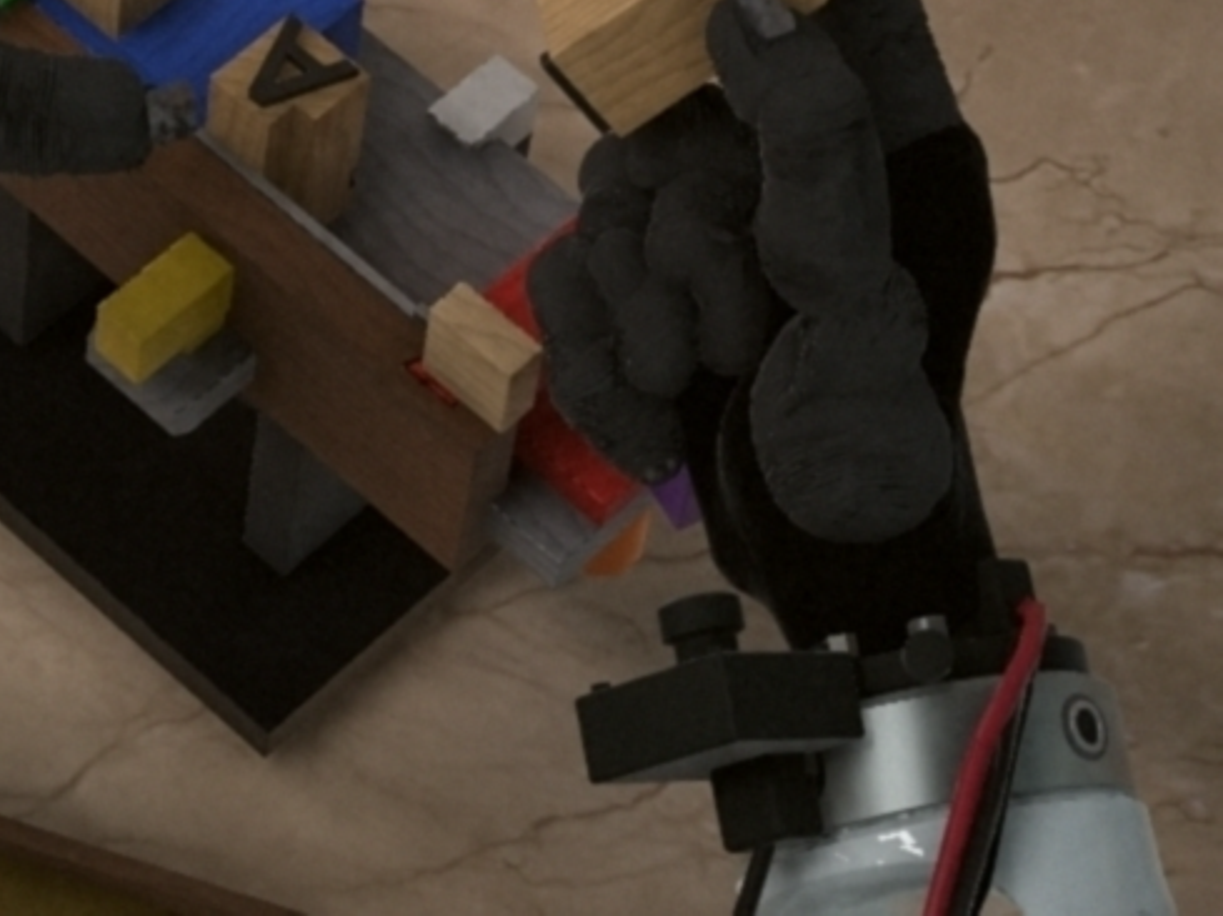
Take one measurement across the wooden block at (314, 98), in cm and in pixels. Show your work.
Real span ≈ 3.3 cm
Edges: (255, 169), (349, 57)
Apparent span = √((349 - 255)² + (169 - 57)²) = 146 px
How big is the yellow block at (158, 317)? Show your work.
Real span ≈ 3.4 cm
Edges: (107, 359), (227, 261)
Apparent span = √((227 - 107)² + (359 - 261)²) = 155 px
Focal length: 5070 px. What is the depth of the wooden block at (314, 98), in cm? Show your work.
Distance = focal length × real span / apparent span = 5070 × 3.3 / 146 = 114.6 cm
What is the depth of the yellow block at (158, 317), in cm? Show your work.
Distance = focal length × real span / apparent span = 5070 × 3.4 / 155 = 111.2 cm
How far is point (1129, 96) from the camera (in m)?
1.375
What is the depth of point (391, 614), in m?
1.243
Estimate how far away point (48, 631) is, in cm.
124.8
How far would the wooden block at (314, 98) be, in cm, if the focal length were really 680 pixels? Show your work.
Distance = focal length × real span / apparent span = 680 × 3.3 / 146 = 15.4 cm
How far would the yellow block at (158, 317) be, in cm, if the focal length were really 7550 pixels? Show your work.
Distance = focal length × real span / apparent span = 7550 × 3.4 / 155 = 165.6 cm
